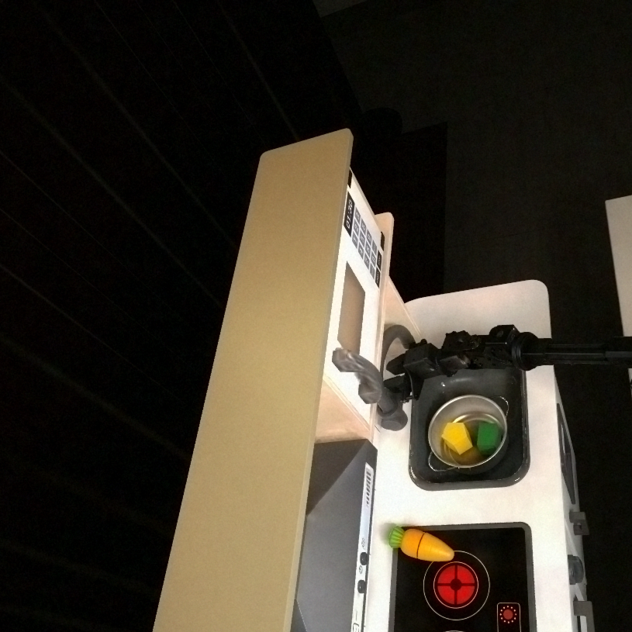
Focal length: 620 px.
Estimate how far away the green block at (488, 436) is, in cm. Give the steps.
True span ≈ 5.0 cm
Edges: (487, 454), (490, 423)
Span in the image = √((490 - 487)² + (454 - 423)²) = 31 px
Depth = focal length · true span / span in the image = 620 · 5.0 / 31 = 100.0 cm
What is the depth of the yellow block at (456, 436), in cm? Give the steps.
True span ≈ 5.4 cm
Edges: (447, 422), (465, 450)
Span in the image = √((465 - 447)² + (450 - 422)²) = 33 px
Depth = focal length · true span / span in the image = 620 · 5.4 / 33 = 101.5 cm
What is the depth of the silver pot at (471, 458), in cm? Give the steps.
True span ≈ 12.4 cm
Edges: (467, 474), (469, 394)
Span in the image = √((469 - 467)² + (474 - 394)²) = 80 px
Depth = focal length · true span / span in the image = 620 · 12.4 / 80 = 96.1 cm
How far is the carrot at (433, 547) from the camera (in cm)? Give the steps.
True span ≈ 4.8 cm
Edges: (418, 545), (453, 551)
Span in the image = √((453 - 418)² + (551 - 545)²) = 36 px
Depth = focal length · true span / span in the image = 620 · 4.8 / 36 = 82.7 cm
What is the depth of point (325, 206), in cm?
67.4
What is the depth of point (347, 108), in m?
2.179
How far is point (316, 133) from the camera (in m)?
2.144
